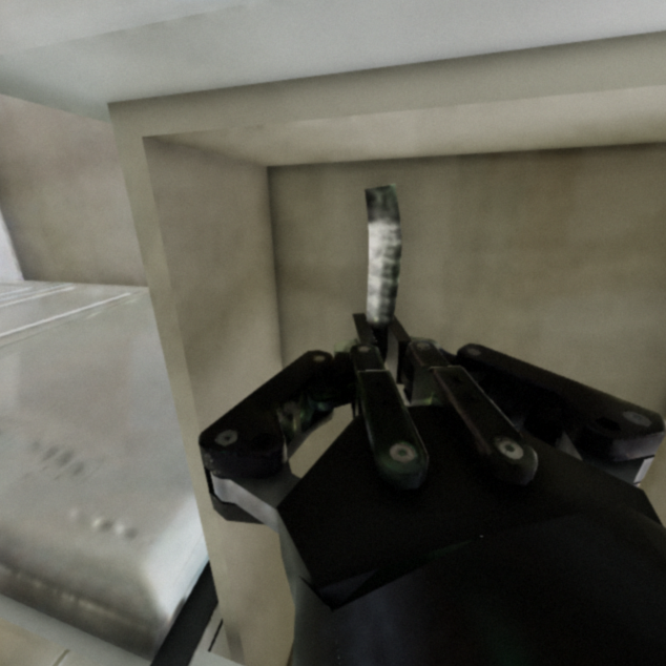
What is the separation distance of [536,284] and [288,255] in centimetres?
14.7

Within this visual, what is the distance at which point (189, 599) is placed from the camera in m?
0.227

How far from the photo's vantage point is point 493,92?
2.80 inches

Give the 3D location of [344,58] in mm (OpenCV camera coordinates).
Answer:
(2, -65, 68)

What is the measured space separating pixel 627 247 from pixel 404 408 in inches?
6.29

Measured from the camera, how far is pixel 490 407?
8.9 cm

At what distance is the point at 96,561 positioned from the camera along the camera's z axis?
0.229m

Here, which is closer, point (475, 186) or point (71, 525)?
point (475, 186)

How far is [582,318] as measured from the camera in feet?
0.580

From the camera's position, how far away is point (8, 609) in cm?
22.2

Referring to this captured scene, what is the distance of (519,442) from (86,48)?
132mm

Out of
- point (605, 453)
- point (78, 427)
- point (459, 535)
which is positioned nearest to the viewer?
point (459, 535)

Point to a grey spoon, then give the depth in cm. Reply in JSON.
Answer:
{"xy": [379, 241], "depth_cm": 14.0}

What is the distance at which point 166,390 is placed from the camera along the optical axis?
0.418m

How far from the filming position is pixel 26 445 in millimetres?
323

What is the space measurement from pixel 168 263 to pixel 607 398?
0.153 metres

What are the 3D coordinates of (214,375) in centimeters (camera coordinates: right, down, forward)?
(-5.8, 2.0, 14.9)

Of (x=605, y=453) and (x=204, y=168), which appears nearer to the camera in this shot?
(x=605, y=453)
